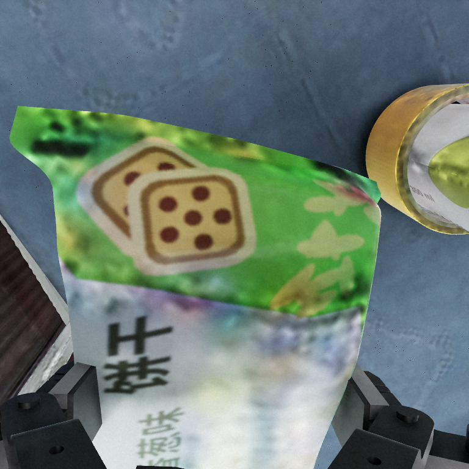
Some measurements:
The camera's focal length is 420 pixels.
(1) sideways offset the tape roll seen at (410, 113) vs gripper
I need it in centimetres.
Solution: 11.0 cm right
(2) how far do I still have to push forward to be even with the tape roll
I need it in centimetres.
Solution: Around 11.1 cm
